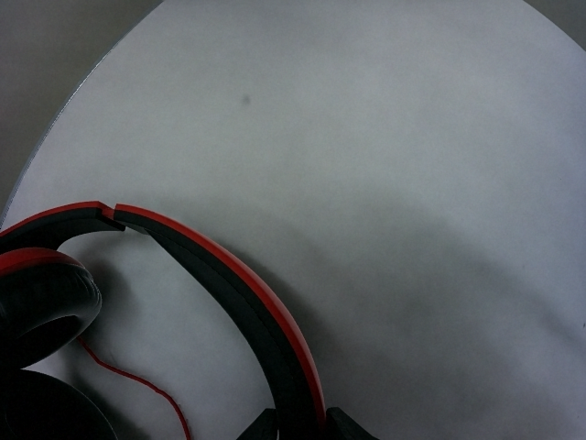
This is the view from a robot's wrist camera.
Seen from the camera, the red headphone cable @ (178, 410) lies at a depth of 12 cm.
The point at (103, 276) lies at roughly 14 cm from the camera.
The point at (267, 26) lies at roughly 16 cm from the camera.
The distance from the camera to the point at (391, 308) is 12 cm.
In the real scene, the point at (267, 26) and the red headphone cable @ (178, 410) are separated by 25 cm, point to point.
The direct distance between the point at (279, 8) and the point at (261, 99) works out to 9 cm.
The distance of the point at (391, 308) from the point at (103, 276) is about 16 cm.
